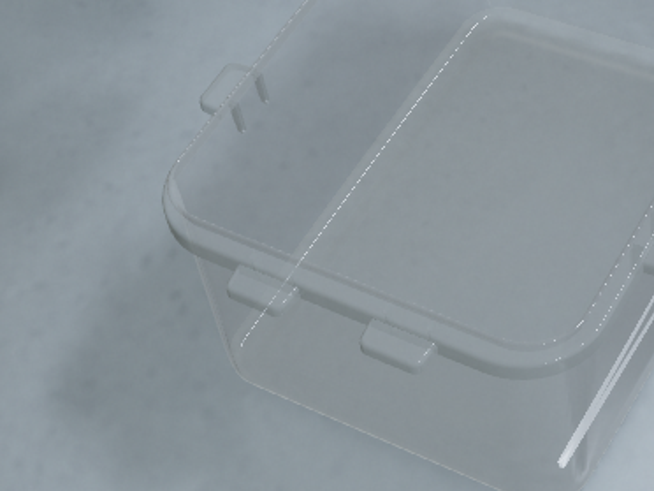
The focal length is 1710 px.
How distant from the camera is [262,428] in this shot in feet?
1.549

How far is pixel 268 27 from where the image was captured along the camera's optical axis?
0.575 metres

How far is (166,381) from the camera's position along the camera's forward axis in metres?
0.487

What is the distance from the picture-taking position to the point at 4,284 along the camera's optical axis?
519mm

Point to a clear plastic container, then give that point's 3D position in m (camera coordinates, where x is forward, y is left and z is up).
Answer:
[341, 233], at (0.510, -0.004, 0.004)

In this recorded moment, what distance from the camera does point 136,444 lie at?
47.5 cm
